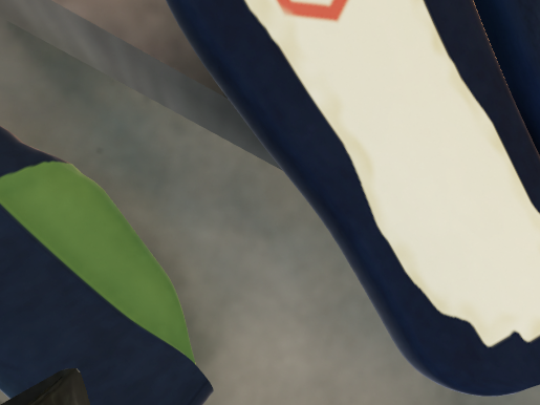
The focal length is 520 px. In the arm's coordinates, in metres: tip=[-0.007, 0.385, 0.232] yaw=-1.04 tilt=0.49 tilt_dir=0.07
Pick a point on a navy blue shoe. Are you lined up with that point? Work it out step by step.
Navy blue shoe: pixel (491, 240)
Where the gripper would land: (235, 277)
Gap right in the image ~ 0.062 m
Gap up in the image ~ 0.026 m
Image right, in the arm's axes = (cos(yaw), sin(yaw)) = (cos(-1.04), sin(-1.04)) = (0.506, -0.862)
Image up, in the arm's axes = (-sin(yaw), cos(yaw)) = (0.862, 0.506)
Move = gap right * image right + gap up * image up = 0.062 * (0.506, -0.862) + 0.026 * (0.862, 0.506) = (0.054, -0.040) m
New position = tip + move = (-0.007, 0.385) + (0.054, -0.040) = (0.047, 0.345) m
Distance to move = sqrt(0.054**2 + (-0.040)**2) = 0.067 m
Lined up (within 0.02 m)? 0.067 >= 0.02, so no
